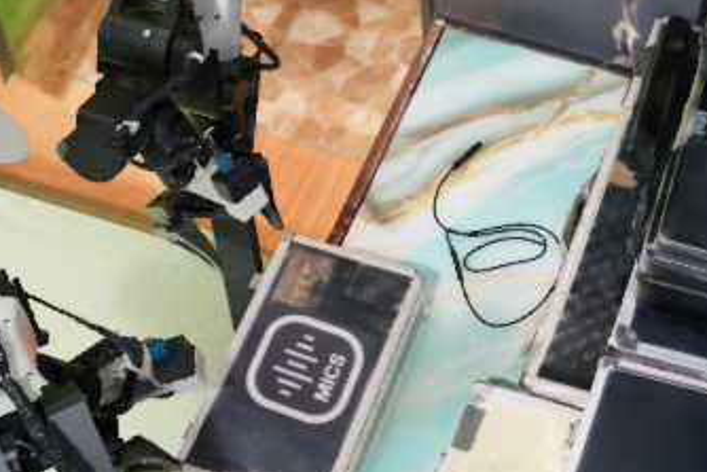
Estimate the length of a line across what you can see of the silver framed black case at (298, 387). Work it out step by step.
Actual size ≈ 16.4 cm
Endpoints: (224, 357), (382, 421)
Size in pixels = √((382 - 224)² + (421 - 357)²) = 170 px
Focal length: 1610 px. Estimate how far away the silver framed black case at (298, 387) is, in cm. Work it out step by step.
Distance from the camera = focal length · actual size / size in pixels = 1610 · 16.4 / 170 = 155.3 cm
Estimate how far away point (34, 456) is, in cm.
109.5
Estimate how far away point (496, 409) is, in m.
1.50
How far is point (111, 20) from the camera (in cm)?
148.5
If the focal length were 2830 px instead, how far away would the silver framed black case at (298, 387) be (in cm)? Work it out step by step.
Distance from the camera = focal length · actual size / size in pixels = 2830 · 16.4 / 170 = 273.0 cm
